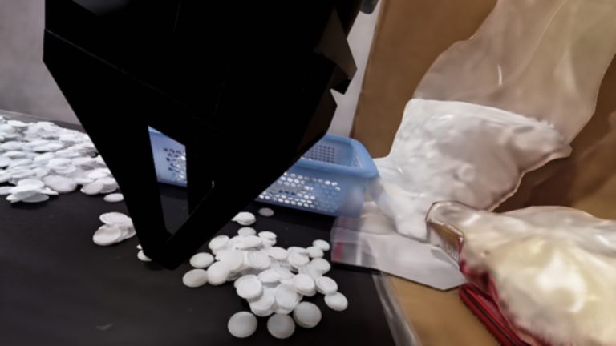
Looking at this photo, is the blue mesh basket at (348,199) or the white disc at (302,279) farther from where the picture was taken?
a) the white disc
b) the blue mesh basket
b)
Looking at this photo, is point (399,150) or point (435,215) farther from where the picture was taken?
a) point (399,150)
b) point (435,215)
a)
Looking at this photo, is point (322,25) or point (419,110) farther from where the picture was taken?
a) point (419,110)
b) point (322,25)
a)
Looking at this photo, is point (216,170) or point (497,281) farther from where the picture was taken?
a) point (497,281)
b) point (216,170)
a)
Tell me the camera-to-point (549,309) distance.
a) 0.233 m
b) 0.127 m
b)
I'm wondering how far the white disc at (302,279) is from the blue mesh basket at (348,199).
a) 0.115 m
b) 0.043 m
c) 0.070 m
a)
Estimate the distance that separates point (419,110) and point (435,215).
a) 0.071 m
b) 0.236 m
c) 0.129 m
c)
